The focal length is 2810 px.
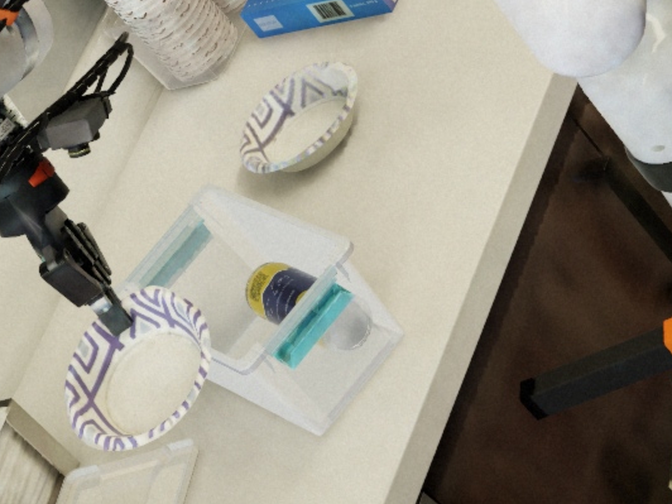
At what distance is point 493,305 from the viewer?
268.6 cm

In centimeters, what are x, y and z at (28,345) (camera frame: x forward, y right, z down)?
(299.1, -32.8, 10.0)

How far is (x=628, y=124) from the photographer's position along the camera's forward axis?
2327 mm

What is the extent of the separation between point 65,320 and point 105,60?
580mm

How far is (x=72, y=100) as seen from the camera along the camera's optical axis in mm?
2448

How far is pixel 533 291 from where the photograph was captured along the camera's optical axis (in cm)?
273.7

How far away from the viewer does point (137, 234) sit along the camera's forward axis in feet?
9.941

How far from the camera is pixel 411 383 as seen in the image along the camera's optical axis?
257.8cm

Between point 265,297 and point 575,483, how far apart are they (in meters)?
0.355

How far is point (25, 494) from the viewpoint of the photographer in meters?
2.752

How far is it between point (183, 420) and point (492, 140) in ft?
1.335

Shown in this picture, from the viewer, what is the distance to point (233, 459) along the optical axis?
2.665 meters

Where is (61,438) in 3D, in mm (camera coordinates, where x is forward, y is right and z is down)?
(2860, -280, 190)
